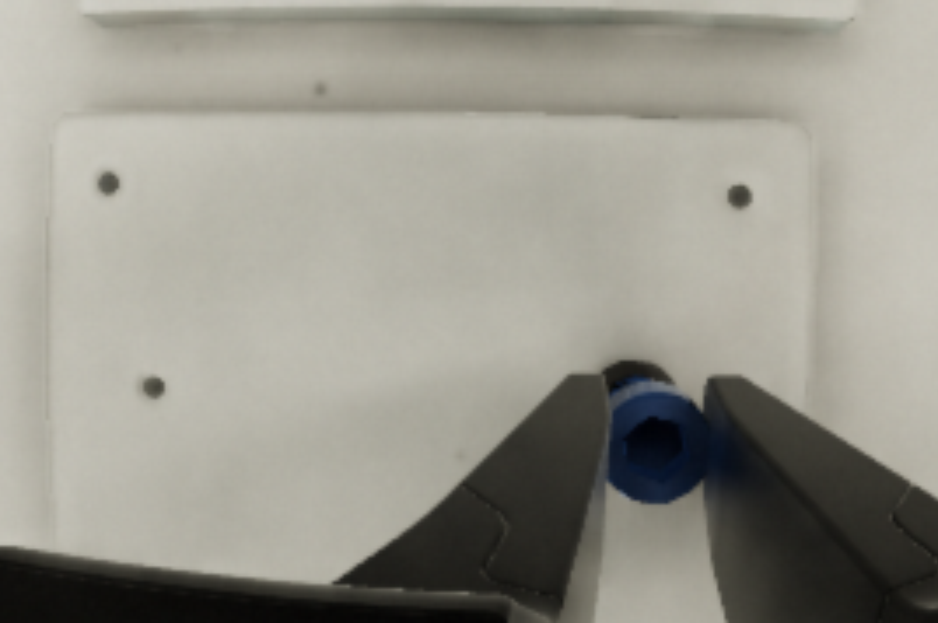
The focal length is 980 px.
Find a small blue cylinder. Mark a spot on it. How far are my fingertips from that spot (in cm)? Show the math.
Where the fingertips would meet: at (642, 417), depth ≈ 11.1 cm
Small blue cylinder: at (670, 439), depth ≈ 10.9 cm
Forward = object depth - fingertip depth = 10.9 - 11.1 = -0.2 cm
Right of the fingertips ≈ 0.3 cm
Down from the fingertips ≈ 0.2 cm
Straight-line distance = sqrt(forward^2 + right^2 + down^2) = sqrt((-0.2)^2 + 0.3^2 + 0.2^2) = 0.4 cm
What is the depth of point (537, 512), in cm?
7.1
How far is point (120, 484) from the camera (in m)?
0.13
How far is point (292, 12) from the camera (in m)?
0.14
